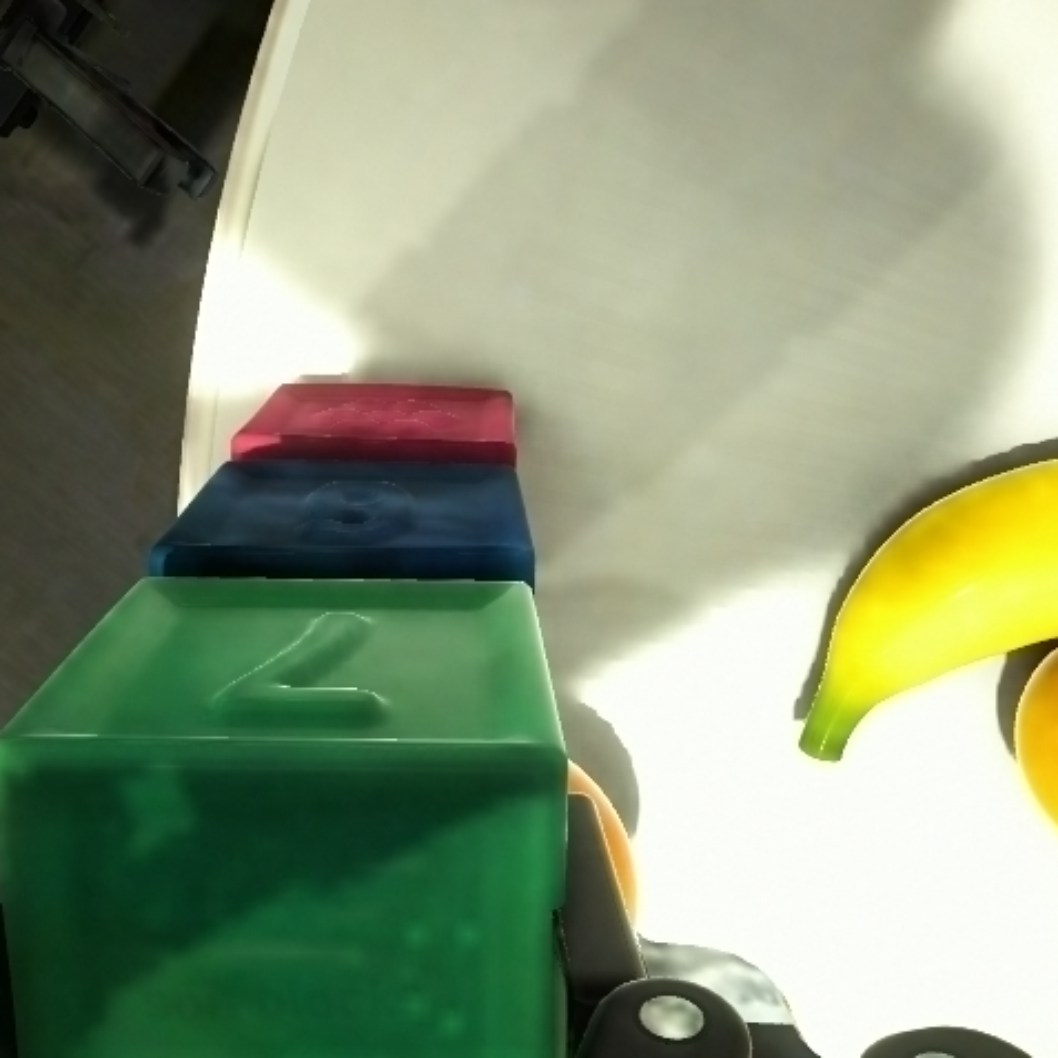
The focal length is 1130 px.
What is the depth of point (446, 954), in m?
0.109
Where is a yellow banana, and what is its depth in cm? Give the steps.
Pixel: (945, 560)
Edges: (931, 506), (997, 653)
Apparent size = √((997 − 931)² + (653 − 506)²) = 161 px
Real size ≈ 3.5 cm
Distance from the camera = focal length × real size / apparent size = 1130 × 3.5 / 161 = 24.6 cm
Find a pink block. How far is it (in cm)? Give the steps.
Pixel: (440, 429)
Edges: (250, 418), (514, 428)
Apparent size = √((514 − 250)² + (428 − 418)²) = 264 px
Real size ≈ 5.3 cm
Distance from the camera = focal length × real size / apparent size = 1130 × 5.3 / 264 = 22.7 cm
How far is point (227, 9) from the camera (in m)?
1.230
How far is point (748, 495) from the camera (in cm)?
27.2
